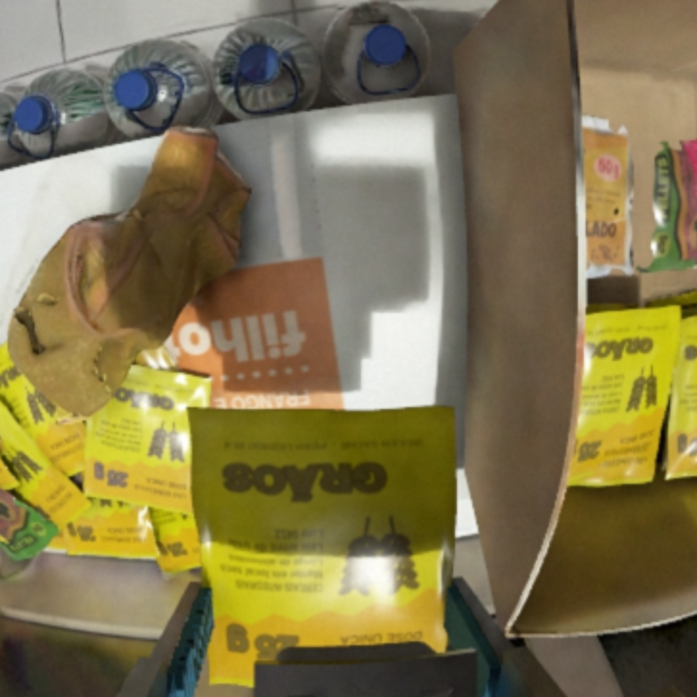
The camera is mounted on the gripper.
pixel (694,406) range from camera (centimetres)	28.9
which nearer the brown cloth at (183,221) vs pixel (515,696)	pixel (515,696)
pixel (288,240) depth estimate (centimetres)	29.8
